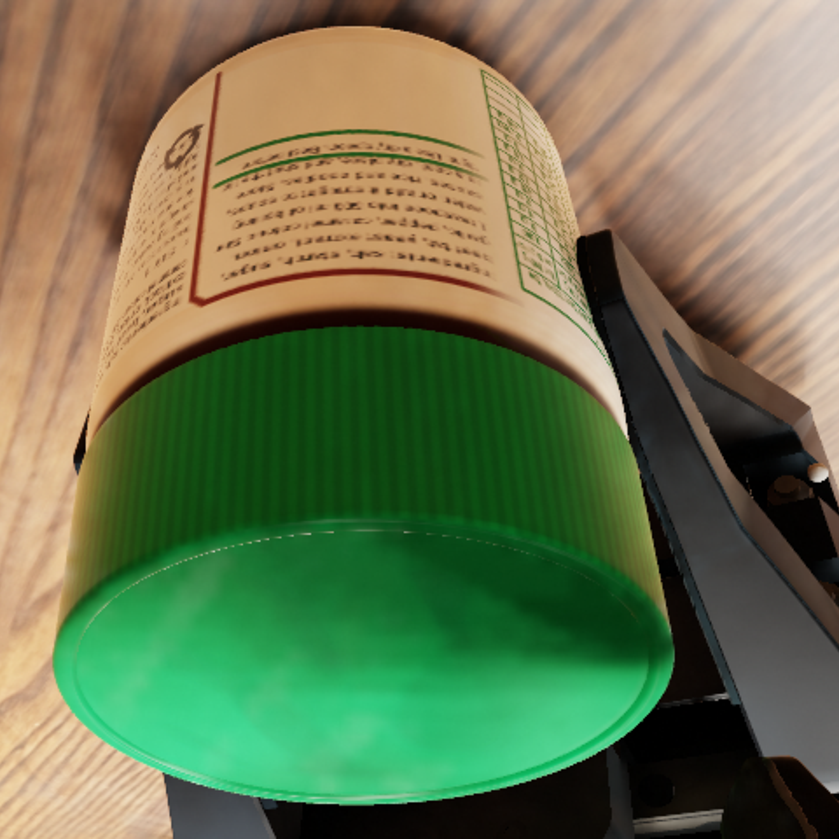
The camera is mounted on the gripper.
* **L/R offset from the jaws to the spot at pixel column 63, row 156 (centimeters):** left by 3.5
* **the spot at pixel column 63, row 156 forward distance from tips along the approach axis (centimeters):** 9.7
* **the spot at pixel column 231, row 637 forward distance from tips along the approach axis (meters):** 0.012
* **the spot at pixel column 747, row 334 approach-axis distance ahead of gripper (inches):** 4.0
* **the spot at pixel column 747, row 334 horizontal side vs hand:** right
